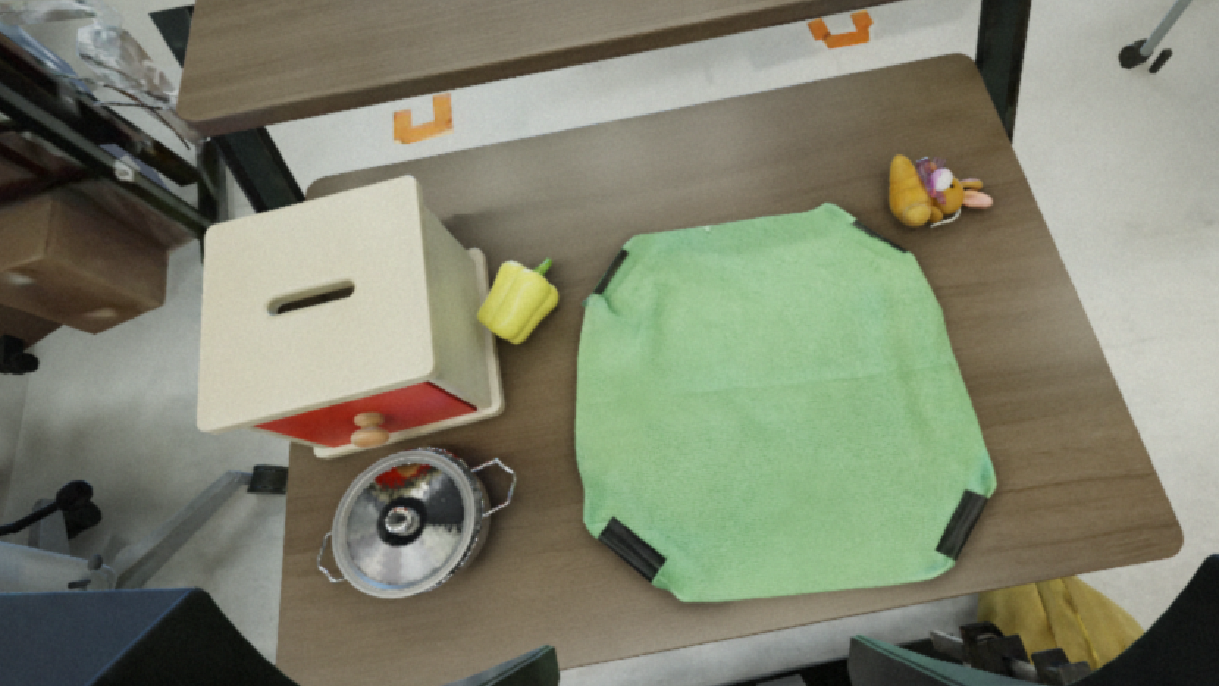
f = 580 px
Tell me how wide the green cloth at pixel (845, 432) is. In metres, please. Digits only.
0.292
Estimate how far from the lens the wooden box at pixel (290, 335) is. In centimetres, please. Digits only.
36.7
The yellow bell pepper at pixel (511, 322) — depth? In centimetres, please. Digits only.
44.4
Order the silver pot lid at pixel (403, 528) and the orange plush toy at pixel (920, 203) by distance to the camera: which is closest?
silver pot lid
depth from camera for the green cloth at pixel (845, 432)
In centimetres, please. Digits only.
43.0
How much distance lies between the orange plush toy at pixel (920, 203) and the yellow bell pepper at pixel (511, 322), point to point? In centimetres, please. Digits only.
33.1
